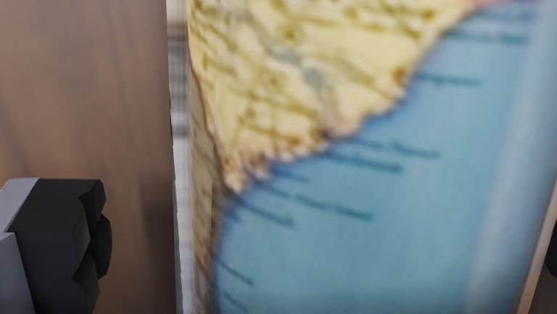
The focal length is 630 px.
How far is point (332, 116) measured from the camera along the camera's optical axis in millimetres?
83

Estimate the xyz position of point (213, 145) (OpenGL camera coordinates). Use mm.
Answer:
(-10, 2, -94)

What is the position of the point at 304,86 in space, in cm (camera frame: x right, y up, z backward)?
(0.3, 0.9, -8.2)

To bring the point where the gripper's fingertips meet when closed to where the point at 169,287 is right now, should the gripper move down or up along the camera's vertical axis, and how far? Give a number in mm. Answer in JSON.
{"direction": "down", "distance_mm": 26}

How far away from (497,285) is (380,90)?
3.6 cm

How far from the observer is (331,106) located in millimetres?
82

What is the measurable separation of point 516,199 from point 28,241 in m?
0.069

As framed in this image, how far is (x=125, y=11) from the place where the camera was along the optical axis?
131mm

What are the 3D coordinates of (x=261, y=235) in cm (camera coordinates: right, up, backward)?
(-0.3, -1.2, -9.3)

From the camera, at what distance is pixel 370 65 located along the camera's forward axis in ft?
0.260

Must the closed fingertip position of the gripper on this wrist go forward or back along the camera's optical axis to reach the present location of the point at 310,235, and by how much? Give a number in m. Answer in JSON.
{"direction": "back", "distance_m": 0.022}

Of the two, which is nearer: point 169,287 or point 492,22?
point 492,22

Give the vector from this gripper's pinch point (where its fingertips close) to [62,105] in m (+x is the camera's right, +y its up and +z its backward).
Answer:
(-0.057, 0.020, -0.030)

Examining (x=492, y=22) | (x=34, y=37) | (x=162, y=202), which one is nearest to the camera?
(x=492, y=22)

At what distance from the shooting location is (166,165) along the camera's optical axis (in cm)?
14.9

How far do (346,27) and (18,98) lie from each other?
3.58 inches

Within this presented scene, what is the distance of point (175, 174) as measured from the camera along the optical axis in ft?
0.368

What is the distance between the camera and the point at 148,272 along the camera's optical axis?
0.165 meters

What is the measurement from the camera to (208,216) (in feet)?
0.331

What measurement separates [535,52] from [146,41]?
0.084 m

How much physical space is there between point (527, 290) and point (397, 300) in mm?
24

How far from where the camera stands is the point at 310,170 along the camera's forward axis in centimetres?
8.6

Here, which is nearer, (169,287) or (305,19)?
(305,19)

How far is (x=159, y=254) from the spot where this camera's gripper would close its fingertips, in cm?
6.6

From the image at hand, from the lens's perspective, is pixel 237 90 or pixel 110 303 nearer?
pixel 237 90

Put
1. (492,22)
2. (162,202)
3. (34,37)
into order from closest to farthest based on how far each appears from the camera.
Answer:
(492,22)
(34,37)
(162,202)
